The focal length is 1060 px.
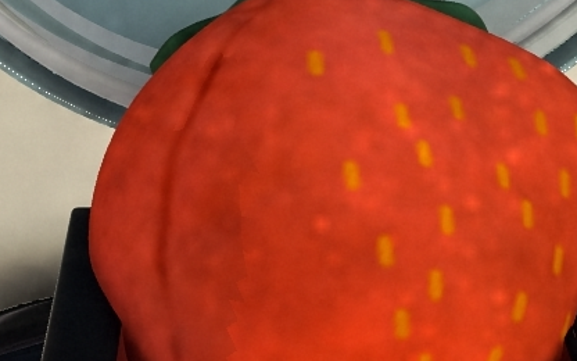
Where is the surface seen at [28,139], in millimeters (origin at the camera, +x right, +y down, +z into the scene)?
(-95, -15, 388)

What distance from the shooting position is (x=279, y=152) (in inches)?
3.52

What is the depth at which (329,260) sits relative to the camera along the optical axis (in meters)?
0.087

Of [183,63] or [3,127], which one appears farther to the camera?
[3,127]

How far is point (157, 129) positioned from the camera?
96mm

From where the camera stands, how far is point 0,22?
0.144 m

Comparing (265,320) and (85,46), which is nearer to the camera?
(265,320)

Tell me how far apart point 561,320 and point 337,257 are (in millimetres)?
22

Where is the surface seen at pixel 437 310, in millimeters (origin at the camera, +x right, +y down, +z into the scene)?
(12, 11, 88)

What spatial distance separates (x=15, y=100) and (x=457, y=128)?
30.7 cm

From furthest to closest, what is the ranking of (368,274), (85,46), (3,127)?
(3,127), (85,46), (368,274)

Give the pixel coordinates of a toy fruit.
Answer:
(379,281)

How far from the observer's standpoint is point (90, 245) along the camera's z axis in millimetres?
102

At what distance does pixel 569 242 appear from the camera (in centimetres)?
9.5

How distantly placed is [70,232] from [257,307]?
0.028m

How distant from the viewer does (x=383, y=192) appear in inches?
3.46

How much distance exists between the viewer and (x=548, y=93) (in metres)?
0.099

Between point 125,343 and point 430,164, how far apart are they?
32 mm
